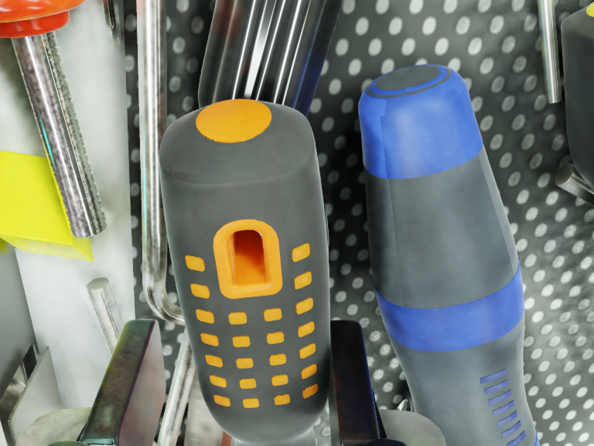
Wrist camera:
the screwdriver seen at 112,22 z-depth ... 6 inches
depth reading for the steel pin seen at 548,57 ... 6 inches
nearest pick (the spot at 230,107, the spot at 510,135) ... the spot at 230,107
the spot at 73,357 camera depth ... 8 inches
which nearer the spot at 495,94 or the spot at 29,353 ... the spot at 495,94
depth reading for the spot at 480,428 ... 6 inches
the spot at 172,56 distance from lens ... 6 inches
